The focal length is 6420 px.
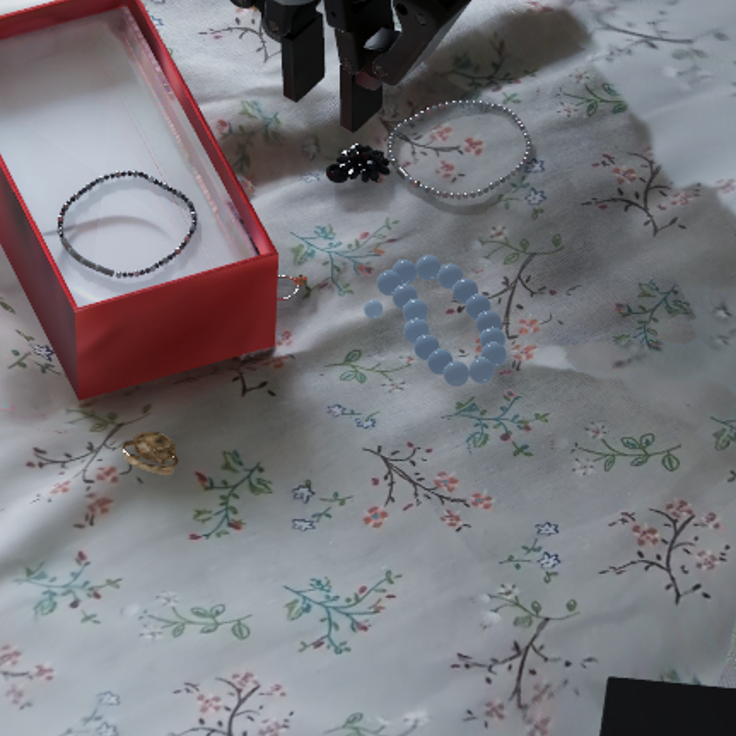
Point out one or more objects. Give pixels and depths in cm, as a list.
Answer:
- light blue bead bracelet [407,297]: 277.9 cm
- red open gift box [82,120]: 282.0 cm

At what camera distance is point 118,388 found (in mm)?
2761

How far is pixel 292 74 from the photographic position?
2738 millimetres

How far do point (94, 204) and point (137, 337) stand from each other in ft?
0.25

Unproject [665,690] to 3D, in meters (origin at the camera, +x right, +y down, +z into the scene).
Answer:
(0.118, 0.128, 2.554)

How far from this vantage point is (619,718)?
2542 millimetres

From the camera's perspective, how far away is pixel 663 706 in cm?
254.8

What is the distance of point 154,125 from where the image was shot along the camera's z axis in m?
2.82

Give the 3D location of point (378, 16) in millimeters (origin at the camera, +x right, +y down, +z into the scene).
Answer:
(4, -148, 2697)

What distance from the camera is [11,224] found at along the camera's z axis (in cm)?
278.5

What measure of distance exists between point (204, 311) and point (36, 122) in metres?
0.13

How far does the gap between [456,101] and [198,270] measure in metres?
0.18

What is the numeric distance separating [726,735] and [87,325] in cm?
35.9

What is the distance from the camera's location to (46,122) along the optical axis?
2.82m

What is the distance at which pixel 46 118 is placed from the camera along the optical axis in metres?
2.82
